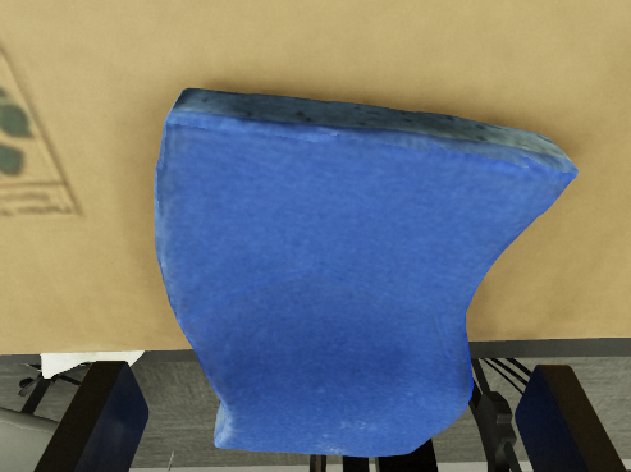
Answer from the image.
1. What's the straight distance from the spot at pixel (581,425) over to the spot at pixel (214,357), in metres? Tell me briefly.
Looks like 0.073 meters.
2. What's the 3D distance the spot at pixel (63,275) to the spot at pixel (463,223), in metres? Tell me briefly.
Looks like 0.094 meters.
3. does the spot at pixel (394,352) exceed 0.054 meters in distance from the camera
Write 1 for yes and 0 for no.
1
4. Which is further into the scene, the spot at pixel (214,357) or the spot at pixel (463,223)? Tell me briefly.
I think the spot at pixel (214,357).
